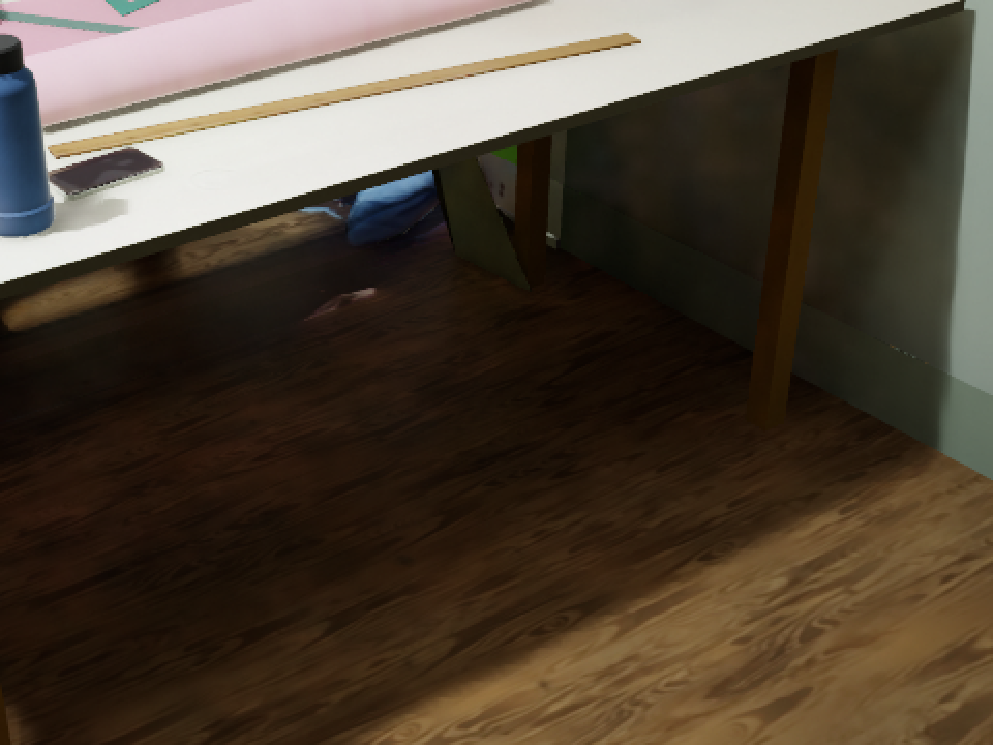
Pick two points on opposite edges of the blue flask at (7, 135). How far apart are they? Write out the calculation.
Actual span ≈ 21.0 cm
Opposite edges: (0, 76), (21, 237)
Span in the image = sqrt((21 - 0)^2 + (237 - 76)^2) = 162 px
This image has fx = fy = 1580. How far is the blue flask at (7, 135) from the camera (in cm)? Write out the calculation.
Depth = focal length * actual span / span in the image = 1580 * 21.0 / 162 = 204.8 cm
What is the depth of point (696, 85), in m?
2.473
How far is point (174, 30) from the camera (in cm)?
243.3
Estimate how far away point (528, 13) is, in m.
2.755
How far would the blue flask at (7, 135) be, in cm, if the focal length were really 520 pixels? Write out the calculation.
Depth = focal length * actual span / span in the image = 520 * 21.0 / 162 = 67.4 cm
